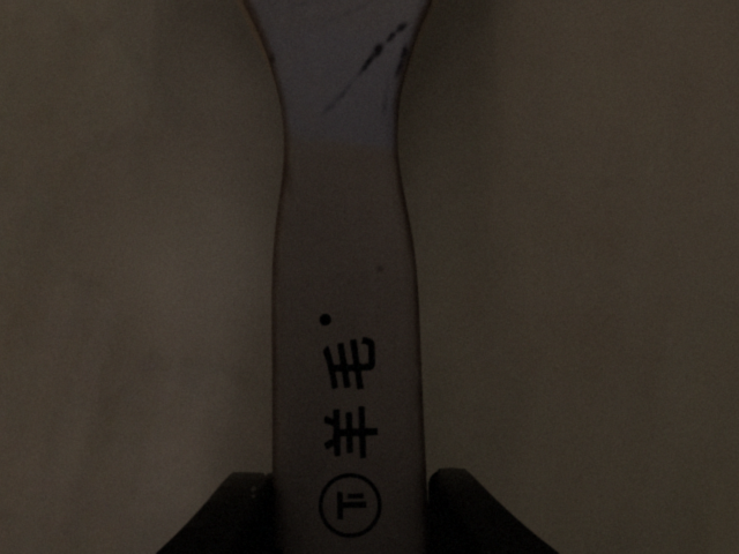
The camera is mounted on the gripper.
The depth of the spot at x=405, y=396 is 11cm.
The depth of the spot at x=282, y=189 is 12cm.
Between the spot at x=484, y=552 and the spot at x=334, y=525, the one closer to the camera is the spot at x=484, y=552.
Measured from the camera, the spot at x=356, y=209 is 12cm away.
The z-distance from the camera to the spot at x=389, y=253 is 11cm.
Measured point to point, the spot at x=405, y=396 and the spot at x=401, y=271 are 2cm apart.
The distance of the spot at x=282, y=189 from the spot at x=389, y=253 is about 2cm.
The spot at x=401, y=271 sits 11cm from the camera.
